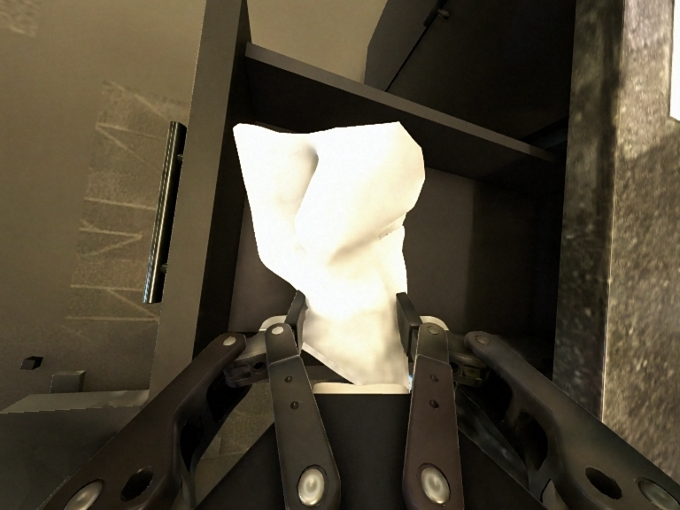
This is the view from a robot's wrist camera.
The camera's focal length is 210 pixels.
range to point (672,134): 8.3 in
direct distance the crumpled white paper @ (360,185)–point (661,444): 15.0 in
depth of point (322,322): 4.5 in
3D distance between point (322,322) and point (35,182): 47.2 in
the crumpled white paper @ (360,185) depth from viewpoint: 2.9 in
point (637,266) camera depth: 7.5 in
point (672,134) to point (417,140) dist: 9.5 in
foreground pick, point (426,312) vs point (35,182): point (426,312)
